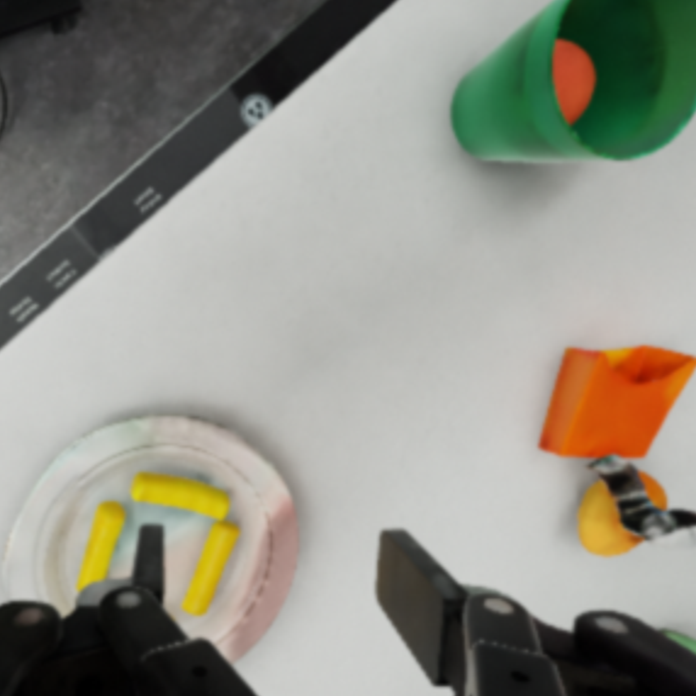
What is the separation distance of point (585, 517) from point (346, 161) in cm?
25.6

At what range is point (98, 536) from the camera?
0.862 feet

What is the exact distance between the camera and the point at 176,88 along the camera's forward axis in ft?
3.54

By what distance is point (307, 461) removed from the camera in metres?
0.33

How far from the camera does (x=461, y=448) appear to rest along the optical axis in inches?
14.91

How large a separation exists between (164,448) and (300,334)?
9.7 centimetres

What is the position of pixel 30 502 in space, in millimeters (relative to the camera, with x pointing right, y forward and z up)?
(-155, 242, -75)

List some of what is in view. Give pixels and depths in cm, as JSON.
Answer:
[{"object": "green cup", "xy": [504, 103], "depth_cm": 29.8}, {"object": "yellow-orange toy fruit", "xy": [612, 514], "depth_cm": 39.4}]

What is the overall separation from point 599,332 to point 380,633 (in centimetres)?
23.0

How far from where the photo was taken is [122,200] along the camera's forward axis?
1.055 ft

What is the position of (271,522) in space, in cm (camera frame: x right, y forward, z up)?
(-4.7, 30.8, -9.5)

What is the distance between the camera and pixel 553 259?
38.9 cm

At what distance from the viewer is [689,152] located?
42.3cm

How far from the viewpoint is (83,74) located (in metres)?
0.99
